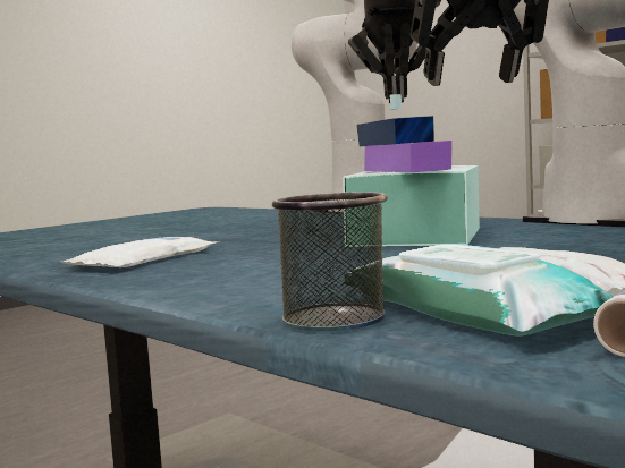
Is it the case that pixel <354, 136> is closer to the camera than the white tissue pack located at <125, 253>? Reply YES or NO.
NO
how far is the teal wipes pack located at <481, 300> from the black mesh pen holder located at <334, 239> in real life
Use inches. Leave out the unit.
4.5
If I drew a straight line from the dark blue box located at <410, 127> to the purple toothpaste box located at <388, 155>, how long would it be? Use inches. Leave out the unit.
2.1
What's the depth of the black mesh pen holder located at <334, 239> in this frame? Use inches. Leave out the unit.
21.2
